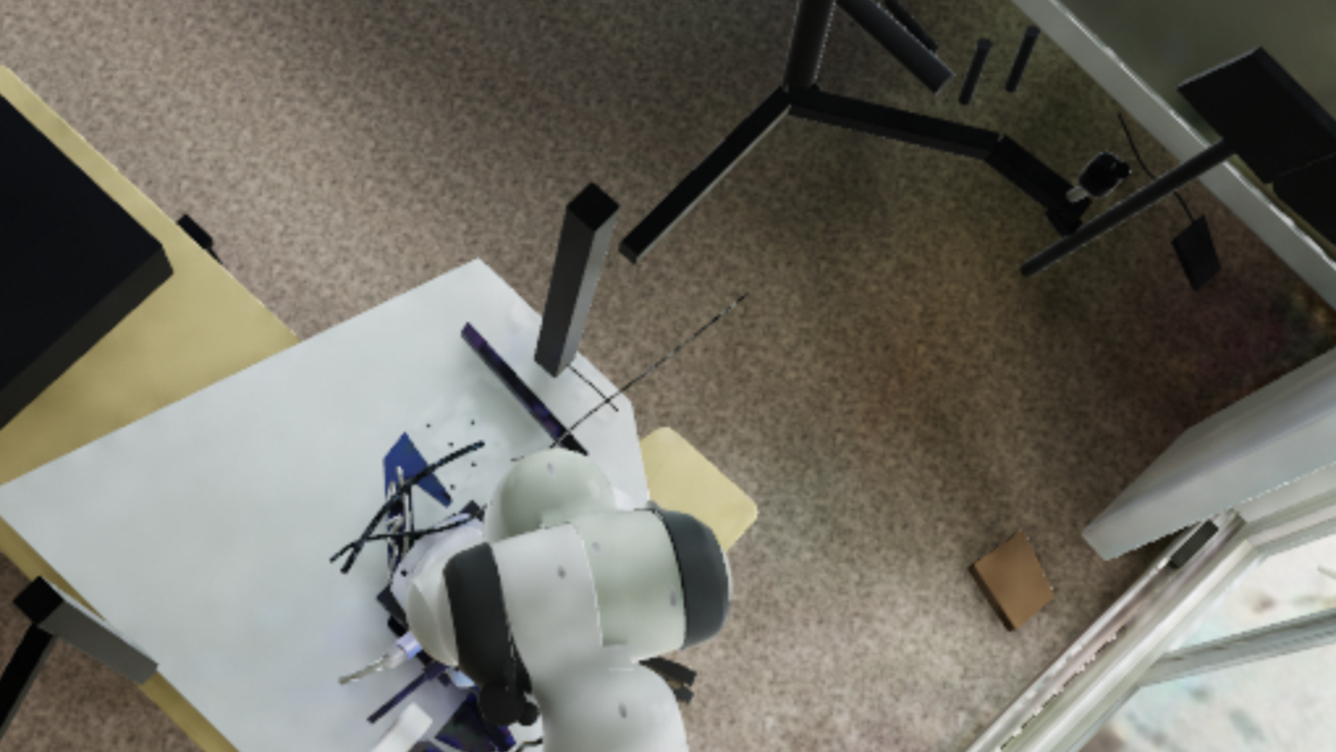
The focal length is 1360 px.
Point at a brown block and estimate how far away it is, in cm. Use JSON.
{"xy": [1009, 564], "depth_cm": 247.1}
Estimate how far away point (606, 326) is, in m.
2.573
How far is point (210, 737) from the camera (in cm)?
167.1
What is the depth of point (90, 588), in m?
1.693
